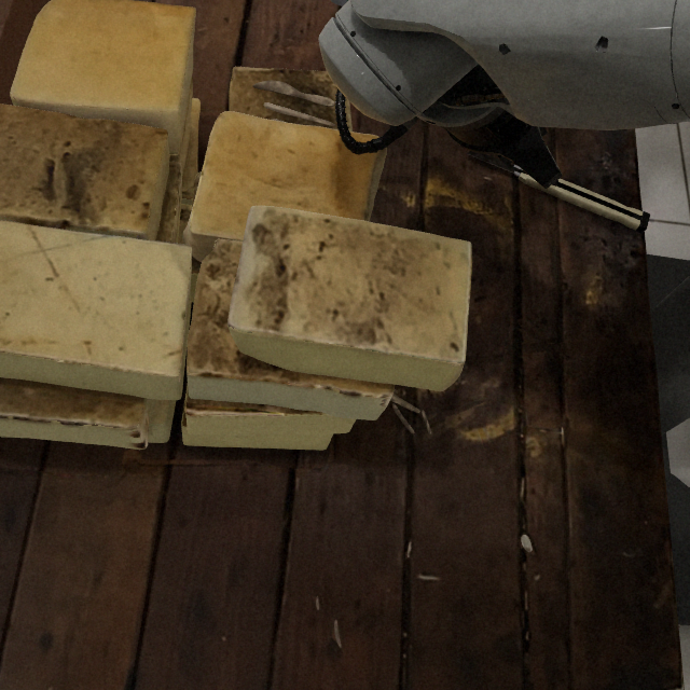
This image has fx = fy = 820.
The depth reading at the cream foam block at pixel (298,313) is 19.5 inches.
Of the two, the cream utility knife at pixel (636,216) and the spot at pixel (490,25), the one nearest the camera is the spot at pixel (490,25).
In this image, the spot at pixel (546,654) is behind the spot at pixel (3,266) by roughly 3.8 inches.
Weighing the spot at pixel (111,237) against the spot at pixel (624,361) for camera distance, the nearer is the spot at pixel (111,237).
